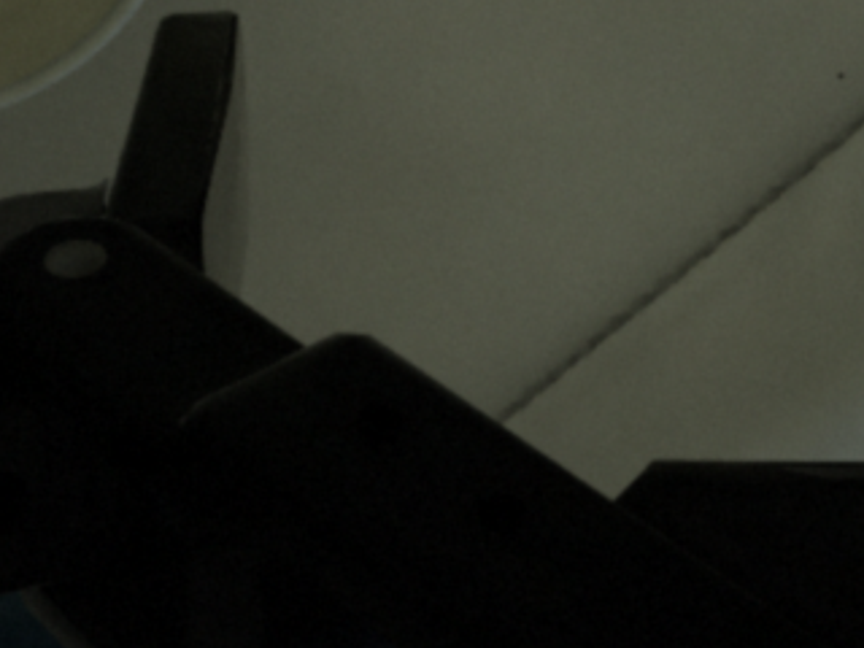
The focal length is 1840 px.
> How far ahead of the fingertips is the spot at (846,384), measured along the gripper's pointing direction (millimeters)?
185 millimeters forward.
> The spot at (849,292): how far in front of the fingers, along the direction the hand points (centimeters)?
18.5 centimeters from the fingertips.
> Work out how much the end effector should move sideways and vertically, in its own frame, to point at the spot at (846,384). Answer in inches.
Move 2.9 inches to the right and 7.0 inches down.
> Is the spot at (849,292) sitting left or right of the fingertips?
Confirmed: right.
